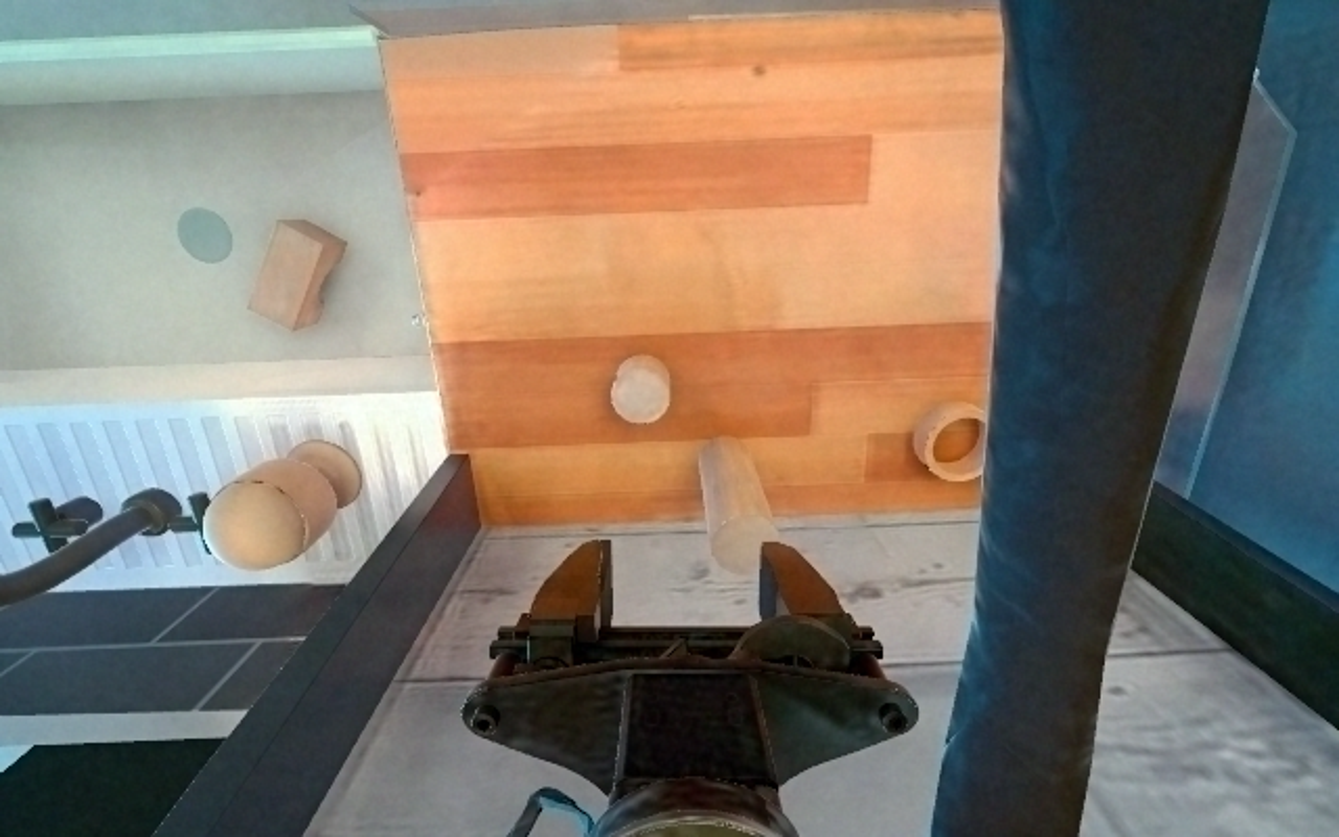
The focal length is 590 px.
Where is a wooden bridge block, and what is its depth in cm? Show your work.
Pixel: (293, 262)
Edges: (277, 324), (314, 224)
Size in pixels = sqrt((314 - 277)**2 + (324 - 224)**2) = 107 px
True size ~ 6.6 cm
Depth = focal length * true size / size in pixels = 590 * 6.6 / 107 = 36.4 cm
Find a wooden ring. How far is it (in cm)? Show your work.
Pixel: (976, 459)
Edges: (947, 479), (952, 401)
Size in pixels = sqrt((952 - 947)**2 + (479 - 401)**2) = 78 px
True size ~ 4.1 cm
Depth = focal length * true size / size in pixels = 590 * 4.1 / 78 = 31.0 cm
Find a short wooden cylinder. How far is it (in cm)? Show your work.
Pixel: (645, 402)
Edges: (640, 355), (640, 424)
Size in pixels = 424 - 355 = 69 px
True size ~ 3.5 cm
Depth = focal length * true size / size in pixels = 590 * 3.5 / 69 = 29.9 cm
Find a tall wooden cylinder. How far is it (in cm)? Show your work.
Pixel: (735, 536)
Edges: (705, 511), (765, 499)
Size in pixels = sqrt((765 - 705)**2 + (511 - 499)**2) = 61 px
True size ~ 2.7 cm
Depth = focal length * true size / size in pixels = 590 * 2.7 / 61 = 26.1 cm
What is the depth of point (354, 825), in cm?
17.4
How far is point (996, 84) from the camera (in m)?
0.269
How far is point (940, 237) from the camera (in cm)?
29.0
